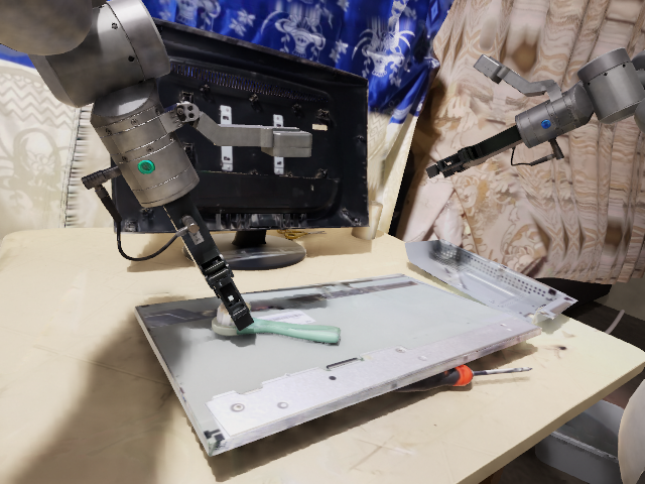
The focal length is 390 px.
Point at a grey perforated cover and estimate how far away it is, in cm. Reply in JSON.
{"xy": [505, 298], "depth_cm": 69.7}
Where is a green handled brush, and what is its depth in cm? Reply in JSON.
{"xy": [221, 320], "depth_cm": 42.0}
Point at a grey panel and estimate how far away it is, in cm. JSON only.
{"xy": [256, 370], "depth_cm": 35.4}
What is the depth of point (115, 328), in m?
0.435
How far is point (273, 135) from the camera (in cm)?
36.8
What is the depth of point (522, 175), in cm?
130.8
